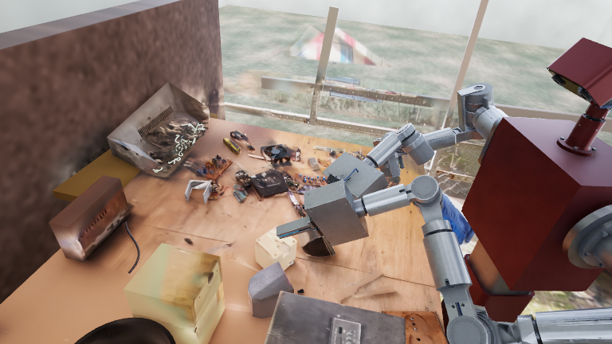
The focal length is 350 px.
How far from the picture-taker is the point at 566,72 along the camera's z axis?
0.61 metres

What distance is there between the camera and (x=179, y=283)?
74.3 cm

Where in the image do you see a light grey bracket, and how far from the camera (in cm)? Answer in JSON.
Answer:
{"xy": [193, 185], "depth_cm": 132.3}

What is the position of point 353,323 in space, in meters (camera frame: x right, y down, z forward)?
(0.091, 0.291, 0.665)

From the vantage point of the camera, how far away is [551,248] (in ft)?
2.22

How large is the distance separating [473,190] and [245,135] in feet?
3.50

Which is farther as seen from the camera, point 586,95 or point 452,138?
point 452,138

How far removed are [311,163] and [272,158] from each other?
6.64 inches

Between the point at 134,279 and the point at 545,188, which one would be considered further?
the point at 134,279

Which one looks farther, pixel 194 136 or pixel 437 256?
pixel 194 136

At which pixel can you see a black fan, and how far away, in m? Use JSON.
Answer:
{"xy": [280, 154], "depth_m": 1.562}

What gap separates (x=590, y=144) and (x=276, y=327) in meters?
0.70

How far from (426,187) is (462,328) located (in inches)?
9.45

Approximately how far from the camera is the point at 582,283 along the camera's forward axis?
0.75m

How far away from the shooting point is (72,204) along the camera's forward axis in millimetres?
1001

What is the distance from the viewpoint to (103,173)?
137.9 cm

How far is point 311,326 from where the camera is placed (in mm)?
656

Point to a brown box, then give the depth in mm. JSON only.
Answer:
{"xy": [76, 222], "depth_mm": 962}

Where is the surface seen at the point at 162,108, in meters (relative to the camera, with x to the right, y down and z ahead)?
(-0.715, -0.317, 1.734)

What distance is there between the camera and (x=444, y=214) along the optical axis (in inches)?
55.35
